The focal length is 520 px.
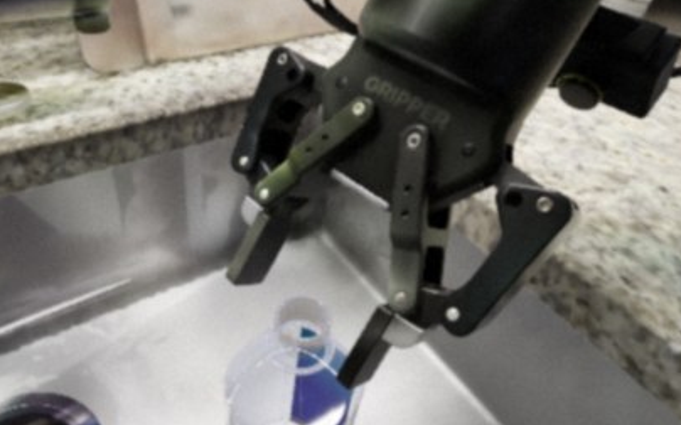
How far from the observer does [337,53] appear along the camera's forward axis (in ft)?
1.512

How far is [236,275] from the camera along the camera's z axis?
0.234 metres

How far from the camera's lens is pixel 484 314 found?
17.7 centimetres

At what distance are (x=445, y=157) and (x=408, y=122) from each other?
0.066 feet

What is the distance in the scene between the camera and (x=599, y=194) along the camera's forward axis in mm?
344

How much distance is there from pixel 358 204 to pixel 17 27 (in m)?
0.327

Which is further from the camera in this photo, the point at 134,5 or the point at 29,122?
the point at 134,5

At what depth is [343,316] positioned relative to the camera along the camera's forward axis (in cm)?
45.6

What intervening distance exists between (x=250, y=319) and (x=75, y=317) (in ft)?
0.470

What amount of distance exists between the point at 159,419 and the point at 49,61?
0.282 m

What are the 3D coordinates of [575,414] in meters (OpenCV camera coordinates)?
(0.147, 0.126, 0.338)

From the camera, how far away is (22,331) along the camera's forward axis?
1.314 ft

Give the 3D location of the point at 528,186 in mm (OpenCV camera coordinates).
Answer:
(60, -8, 173)

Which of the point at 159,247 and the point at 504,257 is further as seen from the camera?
the point at 159,247

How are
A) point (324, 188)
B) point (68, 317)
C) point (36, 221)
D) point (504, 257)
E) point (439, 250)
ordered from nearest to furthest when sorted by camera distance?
point (504, 257) → point (439, 250) → point (324, 188) → point (36, 221) → point (68, 317)

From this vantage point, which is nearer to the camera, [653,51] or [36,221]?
[653,51]

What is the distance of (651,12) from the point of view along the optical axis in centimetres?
57.5

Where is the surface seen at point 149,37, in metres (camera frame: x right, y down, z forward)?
(-0.147, -0.134, 0.392)

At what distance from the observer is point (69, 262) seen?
1.311 ft

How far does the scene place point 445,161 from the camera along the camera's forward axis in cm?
18.9

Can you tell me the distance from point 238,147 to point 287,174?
0.101 feet

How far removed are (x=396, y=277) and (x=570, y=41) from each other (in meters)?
0.100

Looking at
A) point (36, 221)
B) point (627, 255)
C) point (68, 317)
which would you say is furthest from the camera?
point (68, 317)
